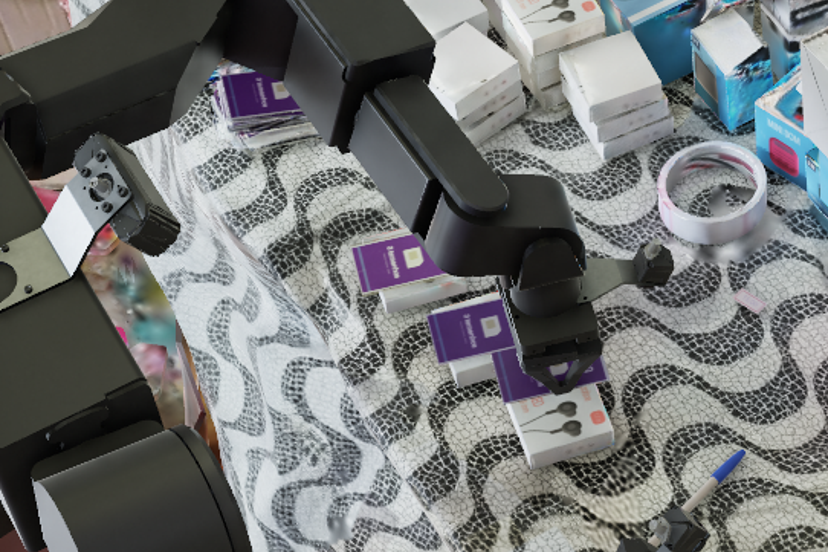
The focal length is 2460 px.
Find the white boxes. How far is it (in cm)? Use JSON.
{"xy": [590, 74], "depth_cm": 226.5}
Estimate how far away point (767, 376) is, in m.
2.133
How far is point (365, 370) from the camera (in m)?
2.163
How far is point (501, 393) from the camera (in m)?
2.056
